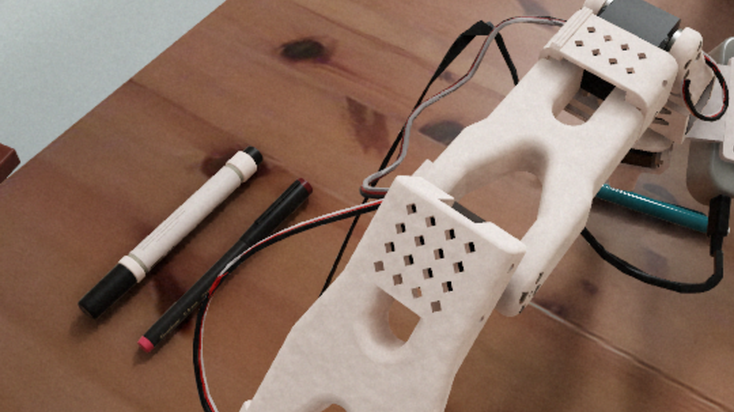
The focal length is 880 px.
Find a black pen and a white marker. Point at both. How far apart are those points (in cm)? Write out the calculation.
Black pen: at (287, 203), depth ≈ 54.2 cm
White marker: at (242, 163), depth ≈ 55.6 cm
Difference in the image plane ≈ 3.9 cm
Depth difference = 55.6 - 54.2 = 1.4 cm
Straight-line distance = sqrt(difference in the image plane^2 + depth difference^2) = sqrt(3.9^2 + 1.4^2) = 4.1 cm
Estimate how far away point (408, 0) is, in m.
0.693
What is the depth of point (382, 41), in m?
0.661
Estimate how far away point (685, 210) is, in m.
0.561
